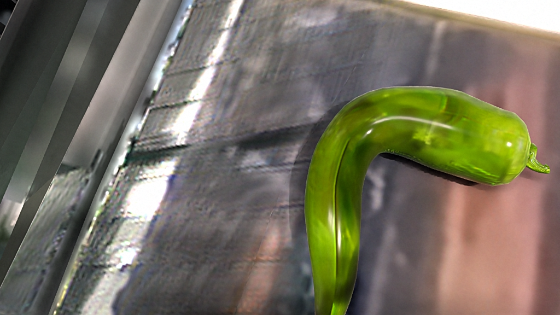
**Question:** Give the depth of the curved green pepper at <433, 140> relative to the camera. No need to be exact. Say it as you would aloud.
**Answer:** Nineteen centimetres

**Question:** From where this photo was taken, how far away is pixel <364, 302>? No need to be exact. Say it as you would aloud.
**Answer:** Twenty centimetres

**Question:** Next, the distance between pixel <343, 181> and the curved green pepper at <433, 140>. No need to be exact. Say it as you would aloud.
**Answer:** Five centimetres

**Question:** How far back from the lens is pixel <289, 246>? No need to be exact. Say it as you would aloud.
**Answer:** Twenty-one centimetres

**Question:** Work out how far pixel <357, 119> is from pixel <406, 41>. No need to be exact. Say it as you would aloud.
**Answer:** Nine centimetres

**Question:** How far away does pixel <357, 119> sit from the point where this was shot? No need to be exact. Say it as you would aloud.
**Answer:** Twenty centimetres

